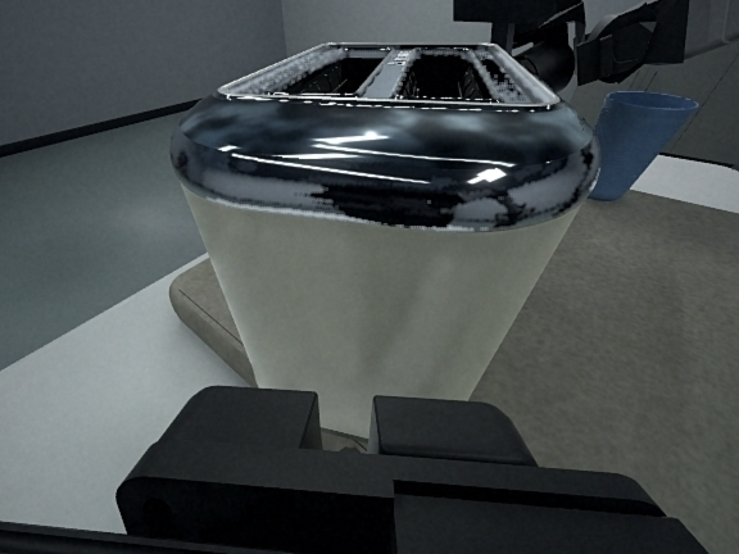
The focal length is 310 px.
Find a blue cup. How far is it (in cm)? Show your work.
Position in the image: (625, 144)
Endpoints: (599, 114), (654, 160)
Size in pixels = sqrt((654 - 599)^2 + (160 - 114)^2) = 72 px
Physical size: about 8.0 cm
Depth = focal length * physical size / size in pixels = 310 * 8.0 / 72 = 34.4 cm
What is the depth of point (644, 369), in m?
0.220
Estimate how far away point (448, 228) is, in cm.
7.7
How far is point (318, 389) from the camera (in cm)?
15.3
